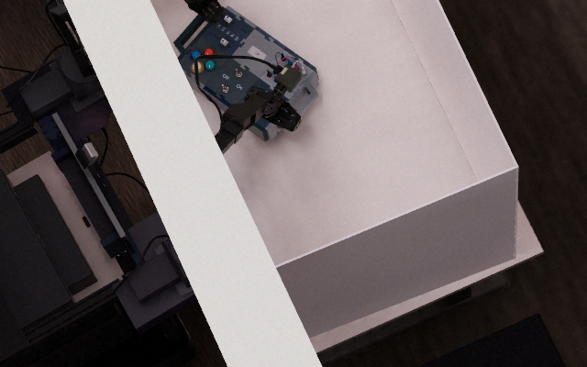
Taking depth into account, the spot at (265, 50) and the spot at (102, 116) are 46 centimeters apart.
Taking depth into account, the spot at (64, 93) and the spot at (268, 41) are 54 centimeters apart.
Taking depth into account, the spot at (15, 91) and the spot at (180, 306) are 74 centimeters apart.
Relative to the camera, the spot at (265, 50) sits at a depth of 464 centimeters.
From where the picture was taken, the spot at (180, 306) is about 444 centimeters away.
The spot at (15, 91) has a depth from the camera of 465 centimeters.
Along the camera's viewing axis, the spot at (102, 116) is 460 centimeters out.
